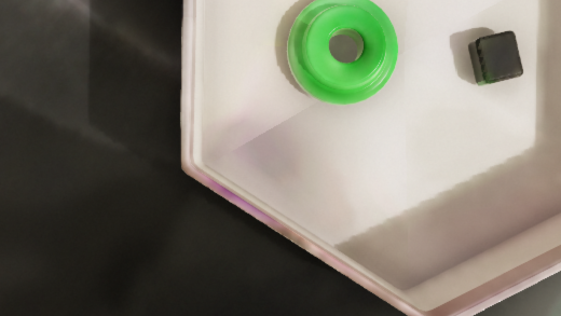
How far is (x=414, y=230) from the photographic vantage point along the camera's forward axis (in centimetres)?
23.0

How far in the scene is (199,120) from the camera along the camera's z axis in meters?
0.22

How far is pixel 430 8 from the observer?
0.23 m

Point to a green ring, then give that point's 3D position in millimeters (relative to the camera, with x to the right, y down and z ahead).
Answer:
[309, 45], at (8, -32, 215)

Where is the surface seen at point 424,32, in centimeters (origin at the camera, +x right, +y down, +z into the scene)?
(4.4, -3.8, 23.0)

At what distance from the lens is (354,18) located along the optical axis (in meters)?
0.22

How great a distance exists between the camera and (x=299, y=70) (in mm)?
221

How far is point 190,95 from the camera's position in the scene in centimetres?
18.5

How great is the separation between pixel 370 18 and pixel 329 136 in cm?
3.7

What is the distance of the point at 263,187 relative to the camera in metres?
0.23

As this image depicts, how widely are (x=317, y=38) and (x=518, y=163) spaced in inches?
2.89

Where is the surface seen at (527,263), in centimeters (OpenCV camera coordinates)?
(6.5, 2.8, 20.0)

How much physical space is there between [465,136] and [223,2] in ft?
0.27

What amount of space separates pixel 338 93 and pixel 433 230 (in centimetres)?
5.1

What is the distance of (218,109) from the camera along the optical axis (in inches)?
8.96
